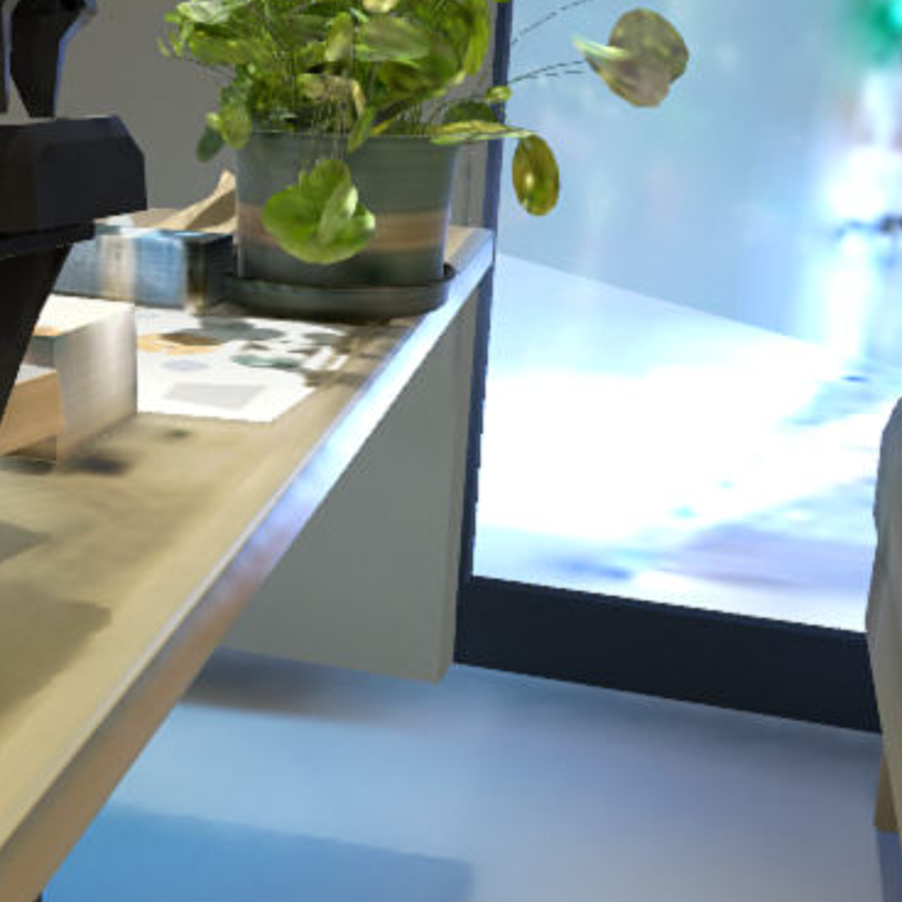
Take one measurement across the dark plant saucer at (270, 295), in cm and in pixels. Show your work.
Physical span ≈ 13.5 cm
Edge pixels: (226, 284), (448, 294)
Span in the image = √((448 - 226)² + (294 - 284)²) = 222 px
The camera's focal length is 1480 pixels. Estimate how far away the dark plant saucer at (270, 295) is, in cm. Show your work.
Distance = focal length × physical span / span in the image = 1480 × 13.5 / 222 = 90.0 cm
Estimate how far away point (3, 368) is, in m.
0.454
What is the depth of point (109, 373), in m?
0.617
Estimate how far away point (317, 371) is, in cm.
74.0
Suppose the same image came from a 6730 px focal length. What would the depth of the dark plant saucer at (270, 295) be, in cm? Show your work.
Distance = focal length × physical span / span in the image = 6730 × 13.5 / 222 = 409.3 cm
